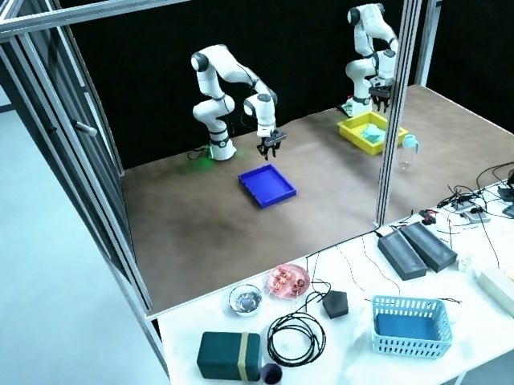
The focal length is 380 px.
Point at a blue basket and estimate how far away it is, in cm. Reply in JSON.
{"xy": [447, 345], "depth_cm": 131.4}
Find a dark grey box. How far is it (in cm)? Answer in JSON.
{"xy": [432, 247], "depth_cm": 173.1}
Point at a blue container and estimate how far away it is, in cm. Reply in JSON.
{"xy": [255, 182], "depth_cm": 229.1}
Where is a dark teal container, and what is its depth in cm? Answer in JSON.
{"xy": [228, 362], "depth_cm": 134.1}
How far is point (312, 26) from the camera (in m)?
2.453
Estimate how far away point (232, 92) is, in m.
2.509
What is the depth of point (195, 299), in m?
1.700
